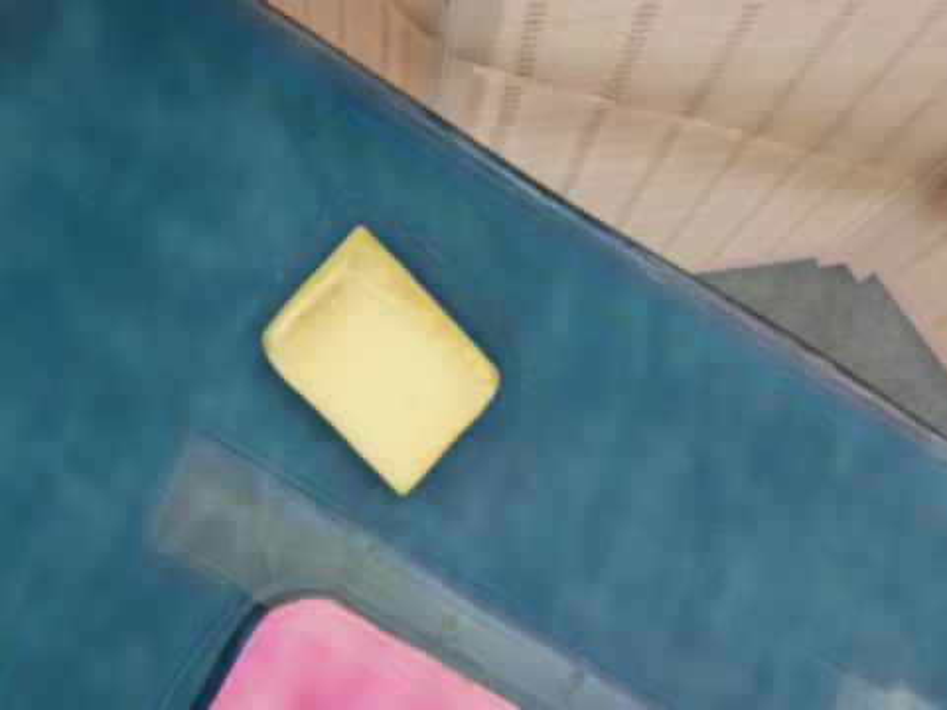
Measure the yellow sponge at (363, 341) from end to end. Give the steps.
Actual size ≈ 10.8 cm
Edge pixels: (306, 283), (457, 437)
Size in pixels = √((457 - 306)² + (437 - 283)²) = 216 px
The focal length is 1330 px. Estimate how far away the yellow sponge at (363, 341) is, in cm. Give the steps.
Depth = focal length · actual size / size in pixels = 1330 · 10.8 / 216 = 66.5 cm
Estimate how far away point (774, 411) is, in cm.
70.6
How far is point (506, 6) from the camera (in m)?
0.75
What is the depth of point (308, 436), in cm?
66.0
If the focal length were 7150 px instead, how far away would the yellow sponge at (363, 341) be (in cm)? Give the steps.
Depth = focal length · actual size / size in pixels = 7150 · 10.8 / 216 = 357.5 cm
